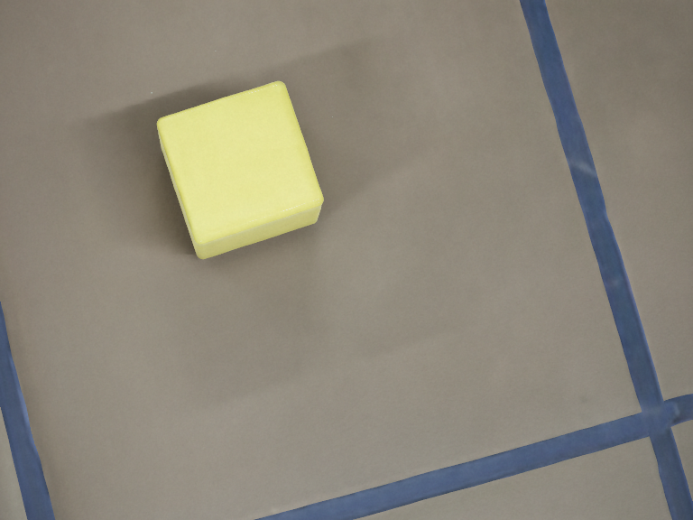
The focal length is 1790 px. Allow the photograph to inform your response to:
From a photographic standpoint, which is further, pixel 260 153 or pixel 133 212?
pixel 133 212

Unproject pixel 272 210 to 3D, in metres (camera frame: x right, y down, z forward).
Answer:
(-0.027, -0.018, 0.653)

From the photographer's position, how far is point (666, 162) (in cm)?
71.6

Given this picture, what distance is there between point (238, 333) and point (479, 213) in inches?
4.18

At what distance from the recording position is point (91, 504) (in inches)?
26.95

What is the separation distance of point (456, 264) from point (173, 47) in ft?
0.462

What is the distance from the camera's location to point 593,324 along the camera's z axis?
706mm

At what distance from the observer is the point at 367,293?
702 mm

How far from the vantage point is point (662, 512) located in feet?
2.290

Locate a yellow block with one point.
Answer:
(235, 196)

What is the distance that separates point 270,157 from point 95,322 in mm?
100

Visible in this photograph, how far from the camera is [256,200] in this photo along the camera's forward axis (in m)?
0.653

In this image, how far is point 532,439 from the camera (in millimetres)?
698

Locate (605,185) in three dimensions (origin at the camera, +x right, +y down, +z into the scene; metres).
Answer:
(0.103, -0.030, 0.713)

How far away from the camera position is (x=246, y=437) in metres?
0.692

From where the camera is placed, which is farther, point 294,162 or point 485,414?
point 485,414

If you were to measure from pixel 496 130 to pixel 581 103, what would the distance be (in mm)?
36
